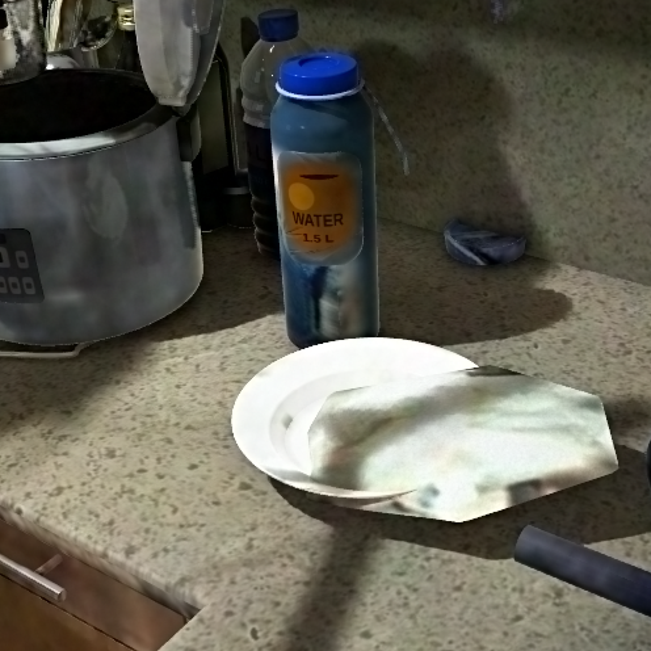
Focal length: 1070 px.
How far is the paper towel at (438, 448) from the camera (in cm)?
83.7
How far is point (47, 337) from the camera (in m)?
1.04
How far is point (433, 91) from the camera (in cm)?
119.3
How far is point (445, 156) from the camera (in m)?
1.22
